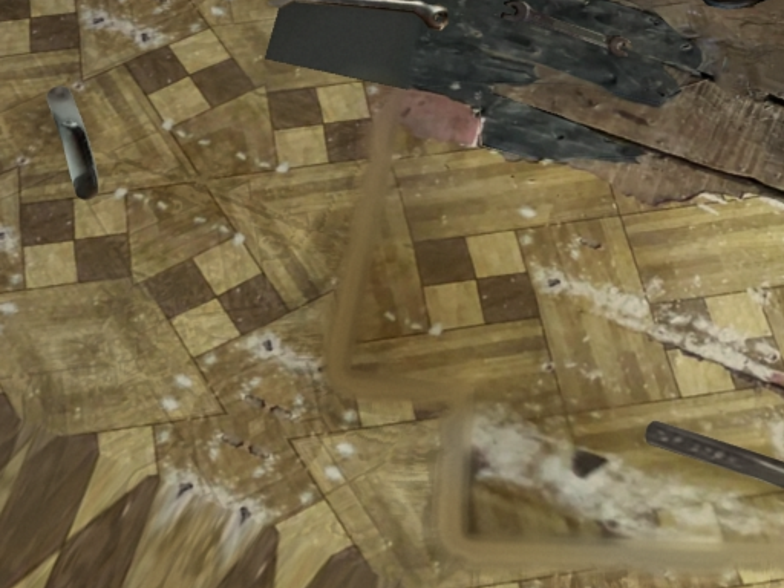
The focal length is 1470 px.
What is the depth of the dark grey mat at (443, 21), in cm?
141.5
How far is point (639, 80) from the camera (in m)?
1.37
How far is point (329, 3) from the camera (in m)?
1.42
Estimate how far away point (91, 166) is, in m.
1.30
